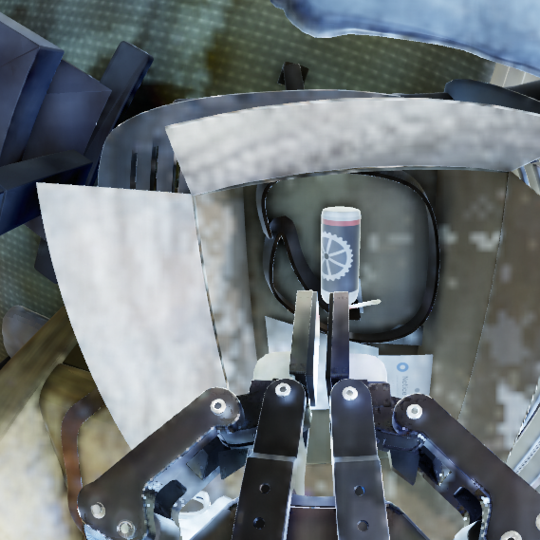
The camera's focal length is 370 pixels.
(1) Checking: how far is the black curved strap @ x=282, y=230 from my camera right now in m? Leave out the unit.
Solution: 0.362
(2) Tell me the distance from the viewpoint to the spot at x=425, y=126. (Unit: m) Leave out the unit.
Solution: 0.159
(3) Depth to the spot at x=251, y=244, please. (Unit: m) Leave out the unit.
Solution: 0.400
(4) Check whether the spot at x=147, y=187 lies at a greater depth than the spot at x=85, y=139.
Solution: No.
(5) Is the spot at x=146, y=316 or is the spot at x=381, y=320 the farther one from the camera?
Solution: spot at x=381, y=320
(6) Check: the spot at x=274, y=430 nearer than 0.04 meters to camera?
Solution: No.
